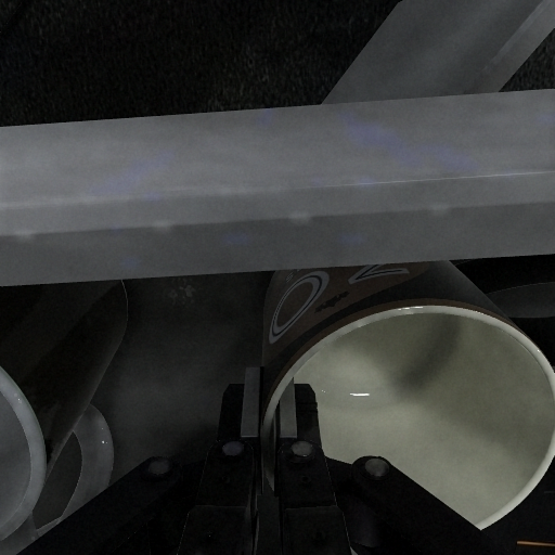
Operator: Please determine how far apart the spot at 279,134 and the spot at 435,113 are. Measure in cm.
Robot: 6
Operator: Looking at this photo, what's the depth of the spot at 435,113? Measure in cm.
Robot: 17
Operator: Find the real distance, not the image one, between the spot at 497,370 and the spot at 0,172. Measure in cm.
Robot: 17
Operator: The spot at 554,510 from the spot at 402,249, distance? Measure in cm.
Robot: 25
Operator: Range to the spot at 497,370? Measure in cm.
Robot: 19
